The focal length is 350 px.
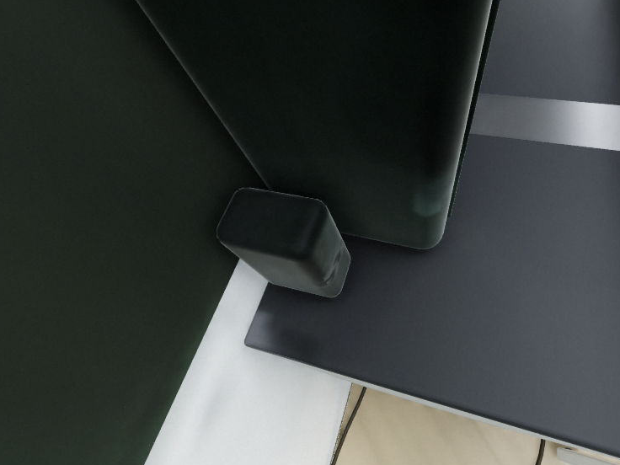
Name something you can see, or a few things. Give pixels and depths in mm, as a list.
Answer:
- black case (283, 251): 176 mm

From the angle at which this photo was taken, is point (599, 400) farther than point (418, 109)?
Yes

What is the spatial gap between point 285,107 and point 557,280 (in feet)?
0.646

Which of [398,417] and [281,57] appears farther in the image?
[398,417]

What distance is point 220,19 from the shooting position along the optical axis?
0.115 metres

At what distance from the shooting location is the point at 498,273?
0.697 feet

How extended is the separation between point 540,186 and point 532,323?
0.338 feet

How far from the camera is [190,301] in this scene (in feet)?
0.645

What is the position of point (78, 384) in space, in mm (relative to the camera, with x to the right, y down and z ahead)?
(-83, 57, 150)

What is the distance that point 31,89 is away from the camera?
0.116m

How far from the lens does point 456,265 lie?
224mm

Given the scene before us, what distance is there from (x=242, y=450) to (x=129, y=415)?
15.6 cm

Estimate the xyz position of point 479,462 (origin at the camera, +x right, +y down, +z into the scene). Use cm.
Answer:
(30.5, 40.2, 56.4)

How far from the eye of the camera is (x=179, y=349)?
0.196m

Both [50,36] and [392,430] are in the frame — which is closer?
[50,36]

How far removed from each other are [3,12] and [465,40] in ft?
0.410

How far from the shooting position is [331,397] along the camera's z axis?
0.537m

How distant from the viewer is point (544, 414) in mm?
173
